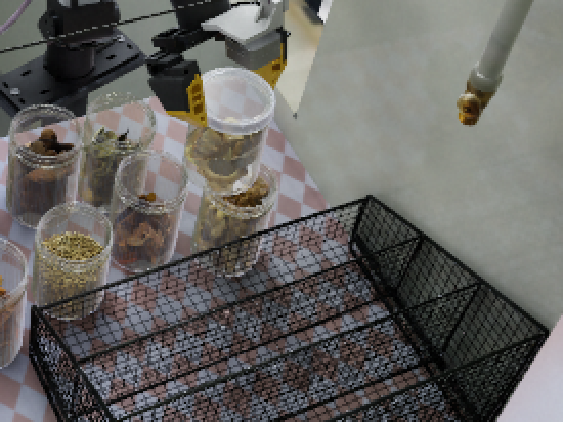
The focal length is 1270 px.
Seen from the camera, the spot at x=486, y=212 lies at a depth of 1.32 m.
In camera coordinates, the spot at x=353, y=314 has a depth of 1.52 m.
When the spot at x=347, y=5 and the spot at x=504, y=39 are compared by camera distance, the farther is the spot at x=347, y=5.
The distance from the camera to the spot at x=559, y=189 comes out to 1.21 m.
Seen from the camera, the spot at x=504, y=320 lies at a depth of 1.34 m.
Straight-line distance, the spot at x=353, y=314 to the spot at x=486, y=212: 0.27 m.
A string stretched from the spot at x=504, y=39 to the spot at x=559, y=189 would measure 0.20 m.
